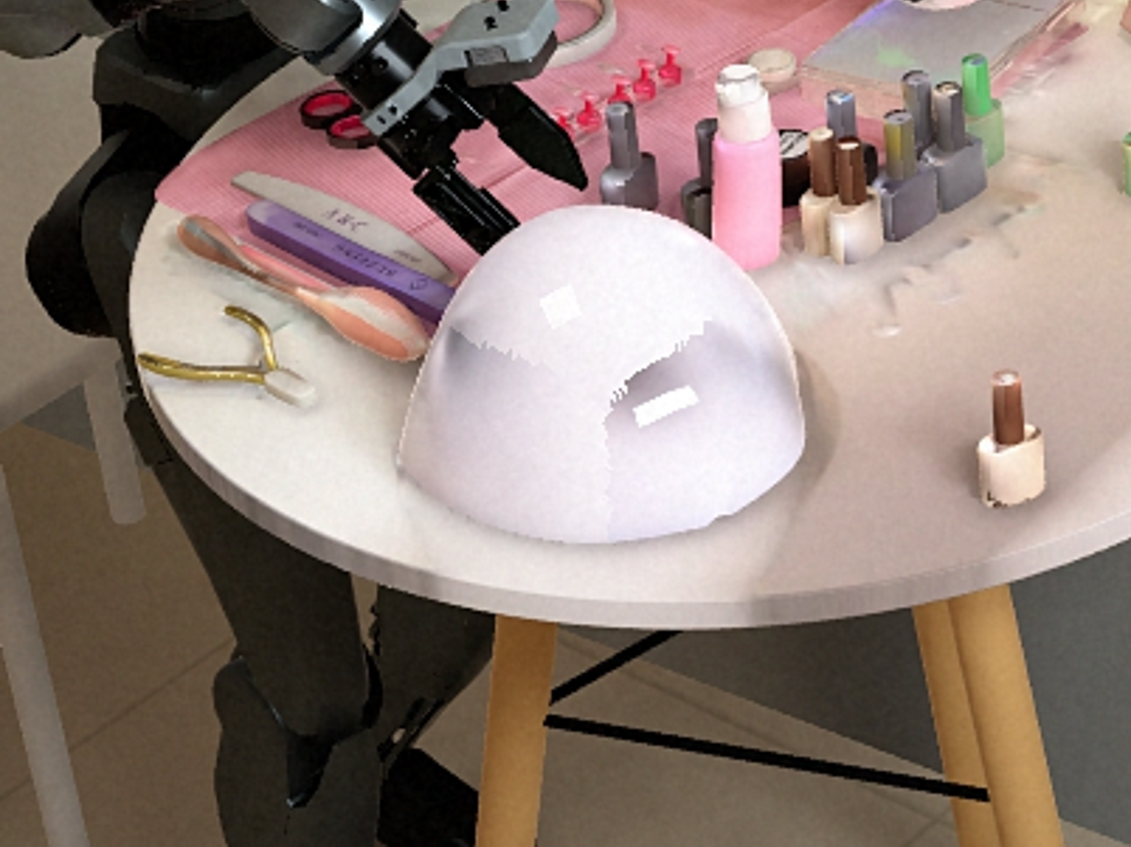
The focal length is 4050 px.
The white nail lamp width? Approximately 0.19 meters.
